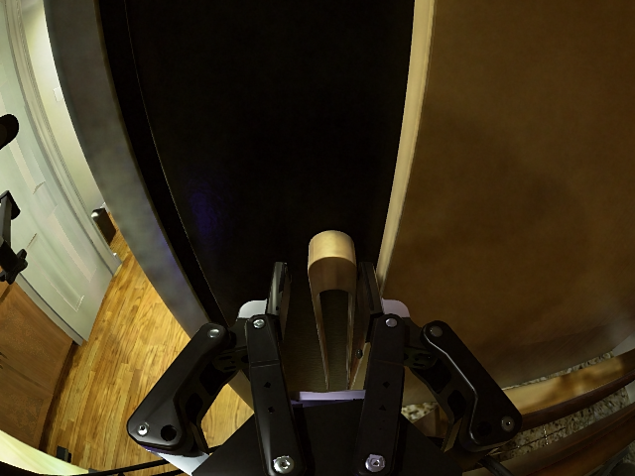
how much deeper in the frame is pixel <48, 302> than the refrigerator door near <65, 34>
[inches] Format: JSON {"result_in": 39.3}
how much deeper in the frame is pixel <289, 215> than pixel <172, 399>
[inches] Format: JSON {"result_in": 2.5}
Report the depth value at pixel <486, 48>. [inches] Format: JSON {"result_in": 2.7}
Where along the depth axis is pixel <378, 453>, counting from the camera? [inches] Format: JSON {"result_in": 2.5}
How far do you reckon the refrigerator door near <65, 34> is from pixel <281, 287>? [inches] Format: JSON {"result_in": 6.4}
Is pixel <281, 287> more than 2 inches from where the picture was taken? Format: JSON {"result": true}
